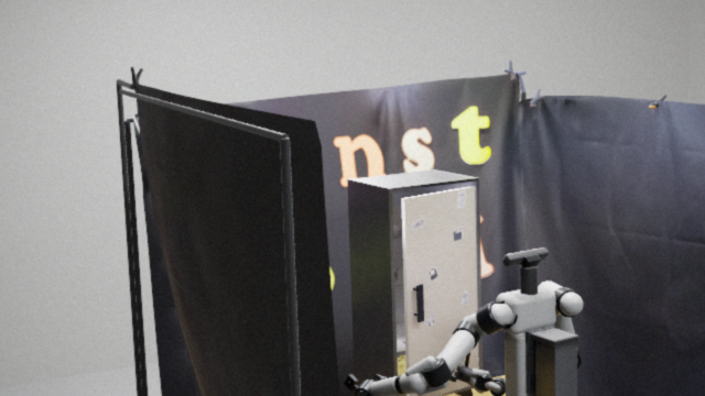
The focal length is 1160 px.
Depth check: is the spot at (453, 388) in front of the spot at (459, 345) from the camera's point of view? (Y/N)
N
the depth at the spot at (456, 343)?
Approximately 3.8 m
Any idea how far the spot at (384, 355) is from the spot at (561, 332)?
Approximately 0.8 m
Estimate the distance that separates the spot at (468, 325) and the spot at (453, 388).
Approximately 0.6 m
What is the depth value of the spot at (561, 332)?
Approximately 3.9 m
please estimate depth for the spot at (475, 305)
Approximately 4.5 m
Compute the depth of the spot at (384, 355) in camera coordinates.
Approximately 4.4 m
